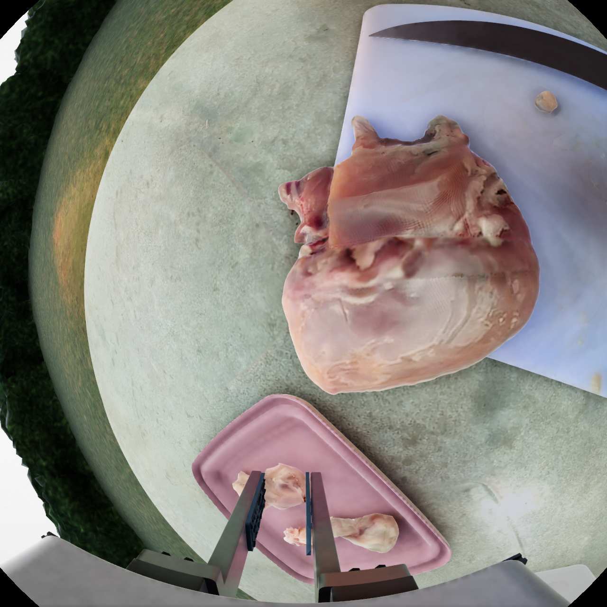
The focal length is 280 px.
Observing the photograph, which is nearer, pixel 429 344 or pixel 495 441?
pixel 429 344

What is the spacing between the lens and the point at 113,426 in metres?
0.344

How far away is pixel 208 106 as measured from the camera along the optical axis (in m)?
0.164

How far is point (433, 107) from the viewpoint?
0.096 meters

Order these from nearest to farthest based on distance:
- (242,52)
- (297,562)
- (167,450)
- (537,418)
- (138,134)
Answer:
(537,418)
(242,52)
(297,562)
(138,134)
(167,450)

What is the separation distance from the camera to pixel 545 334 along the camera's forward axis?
0.088 metres

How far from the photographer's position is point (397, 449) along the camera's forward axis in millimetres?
132

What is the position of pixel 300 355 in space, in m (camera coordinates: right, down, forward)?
(-0.001, 0.021, 0.109)

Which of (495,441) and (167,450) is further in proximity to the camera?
(167,450)

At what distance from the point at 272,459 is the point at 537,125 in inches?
9.75

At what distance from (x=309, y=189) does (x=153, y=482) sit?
43.2cm

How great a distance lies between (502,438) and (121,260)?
34.2cm

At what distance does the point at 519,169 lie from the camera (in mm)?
84

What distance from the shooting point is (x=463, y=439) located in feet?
0.374

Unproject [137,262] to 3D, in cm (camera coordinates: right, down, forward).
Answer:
(-15.5, -3.8, 22.6)

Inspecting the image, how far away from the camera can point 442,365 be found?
0.266 feet

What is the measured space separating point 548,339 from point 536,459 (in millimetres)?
70

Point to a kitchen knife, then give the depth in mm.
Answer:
(444,35), 80 mm
